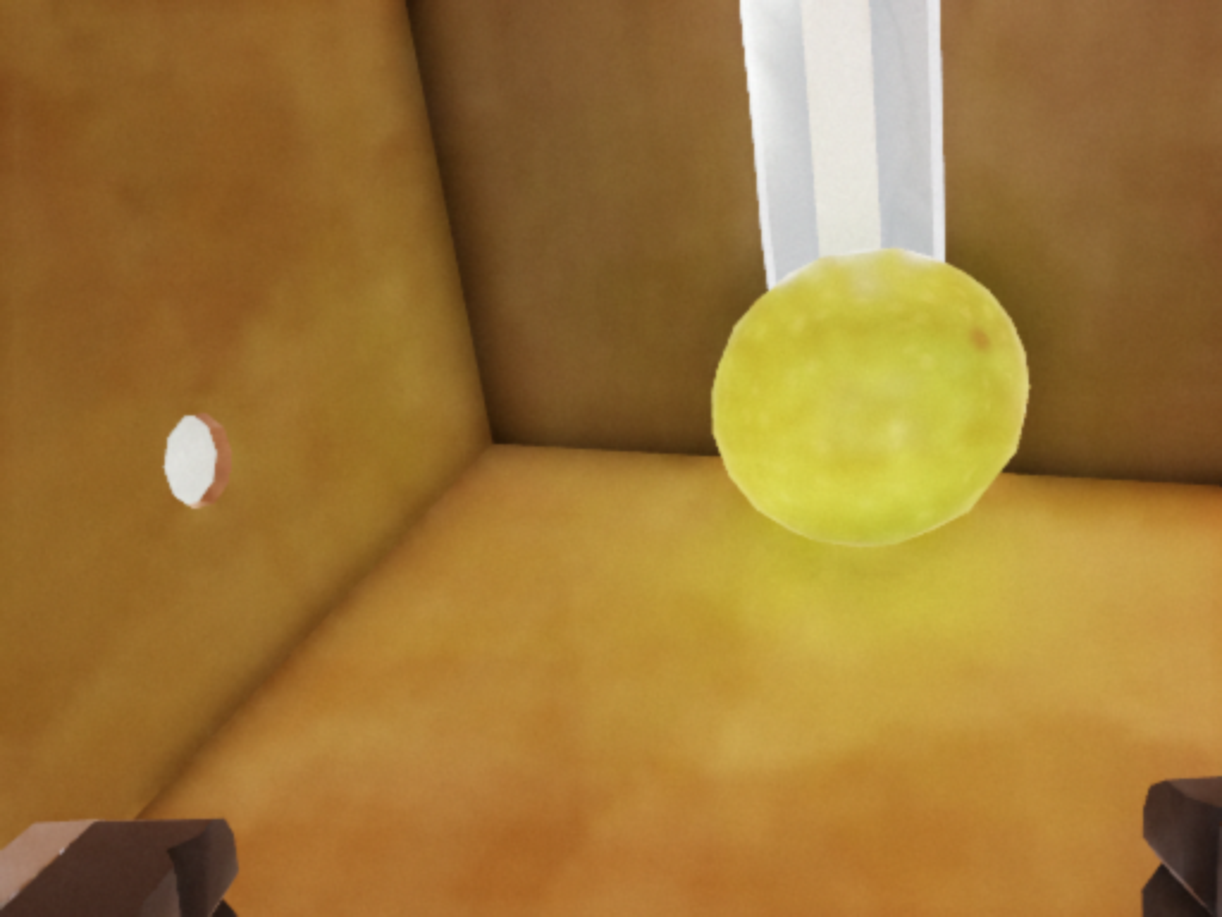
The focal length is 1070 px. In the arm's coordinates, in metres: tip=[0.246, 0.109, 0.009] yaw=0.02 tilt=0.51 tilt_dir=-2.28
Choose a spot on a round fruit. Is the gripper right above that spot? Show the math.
Round fruit: pixel (910, 357)
Going straight down, the gripper lands at: (871, 369)
Gap right in the picture: about 0.006 m
Gap up in the picture: about 0.002 m
Picture right, in the arm's axes = (cos(yaw), sin(yaw)) = (cos(0.02), sin(0.02)) = (1.000, 0.020)
Picture up, in the arm's axes = (-sin(yaw), cos(yaw)) = (-0.020, 1.000)
Move = gap right * picture right + gap up * picture up = 0.006 * (1.000, 0.020) + 0.002 * (-0.020, 1.000) = (0.006, 0.002) m
Target = tip + move = (0.246, 0.109) + (0.006, 0.002) = (0.252, 0.111) m
Length of the move = sqrt(0.006^2 + 0.002^2) = 0.006 m
Lined up (within 0.02 m)? 0.006 < 0.02, so yes
